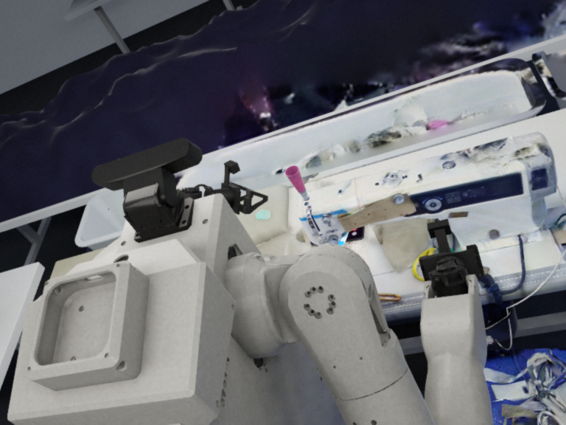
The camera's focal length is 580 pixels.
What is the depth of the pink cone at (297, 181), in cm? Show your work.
Real span ≈ 8.0 cm
Edge pixels: (288, 167), (305, 191)
Apparent span = sqrt((305 - 288)^2 + (191 - 167)^2) = 29 px
Distance = focal length * real span / apparent span = 580 * 8.0 / 29 = 160.0 cm
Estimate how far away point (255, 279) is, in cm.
82.2
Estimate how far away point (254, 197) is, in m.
1.957
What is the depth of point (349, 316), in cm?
77.0
